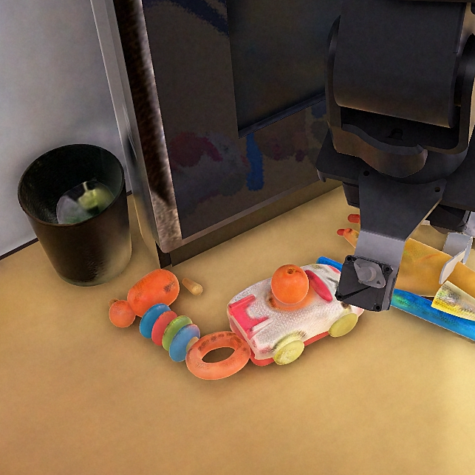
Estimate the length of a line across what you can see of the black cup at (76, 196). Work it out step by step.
Real size ≈ 11.1 cm
Edge pixels: (53, 149), (116, 276)
Apparent size = √((116 − 53)² + (276 − 149)²) = 142 px
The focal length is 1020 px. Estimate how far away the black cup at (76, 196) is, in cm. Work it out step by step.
Depth = focal length × real size ÷ apparent size = 1020 × 11.1 ÷ 142 = 79.7 cm
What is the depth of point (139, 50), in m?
0.622
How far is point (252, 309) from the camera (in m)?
0.726
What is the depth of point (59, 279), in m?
0.811
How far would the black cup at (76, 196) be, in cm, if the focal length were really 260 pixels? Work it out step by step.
Depth = focal length × real size ÷ apparent size = 260 × 11.1 ÷ 142 = 20.3 cm
